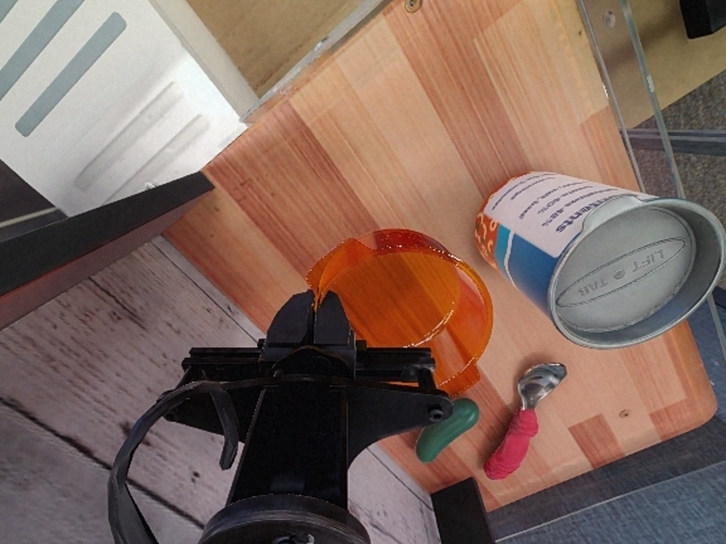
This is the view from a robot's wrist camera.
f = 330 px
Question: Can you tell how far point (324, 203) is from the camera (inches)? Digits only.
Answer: 7.5

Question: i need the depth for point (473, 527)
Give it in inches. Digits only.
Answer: 10.8

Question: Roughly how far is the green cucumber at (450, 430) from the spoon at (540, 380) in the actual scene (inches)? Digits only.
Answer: 3.1

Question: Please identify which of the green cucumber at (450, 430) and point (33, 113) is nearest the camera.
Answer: point (33, 113)

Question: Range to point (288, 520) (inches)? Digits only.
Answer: 2.4

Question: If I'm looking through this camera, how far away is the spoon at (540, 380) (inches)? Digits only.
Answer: 10.1

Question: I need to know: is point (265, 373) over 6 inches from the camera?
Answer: No.

